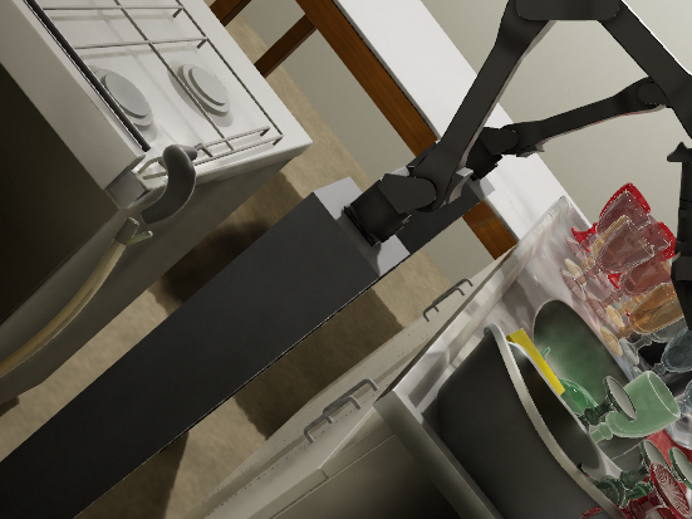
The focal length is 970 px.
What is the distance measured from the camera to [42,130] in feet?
4.013

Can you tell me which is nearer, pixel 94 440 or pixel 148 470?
pixel 94 440

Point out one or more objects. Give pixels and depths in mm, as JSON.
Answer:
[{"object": "red goblet", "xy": [661, 475], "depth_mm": 1067}, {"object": "pink goblet", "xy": [633, 246], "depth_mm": 1849}, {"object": "grey drying rack", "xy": [479, 415], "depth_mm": 1082}, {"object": "amber goblet", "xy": [661, 298], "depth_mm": 1836}]

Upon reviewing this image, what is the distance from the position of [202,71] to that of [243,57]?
0.718 ft

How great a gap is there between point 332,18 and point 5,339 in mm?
1317

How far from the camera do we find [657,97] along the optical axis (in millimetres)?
1686

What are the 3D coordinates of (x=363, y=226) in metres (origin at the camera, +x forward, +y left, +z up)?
(1.309, -0.024, 0.043)

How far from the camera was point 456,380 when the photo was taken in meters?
1.144

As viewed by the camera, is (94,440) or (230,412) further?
(230,412)

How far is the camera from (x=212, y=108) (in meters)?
1.451

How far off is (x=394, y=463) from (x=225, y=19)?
5.771 ft

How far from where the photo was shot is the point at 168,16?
61.61 inches

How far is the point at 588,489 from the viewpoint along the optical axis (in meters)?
1.016

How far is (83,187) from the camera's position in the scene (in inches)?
48.10

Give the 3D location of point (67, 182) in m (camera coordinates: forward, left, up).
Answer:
(1.228, 0.337, 0.092)

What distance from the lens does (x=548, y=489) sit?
103.9 cm

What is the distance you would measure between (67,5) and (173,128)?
0.206 metres

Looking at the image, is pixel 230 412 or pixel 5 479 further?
pixel 230 412
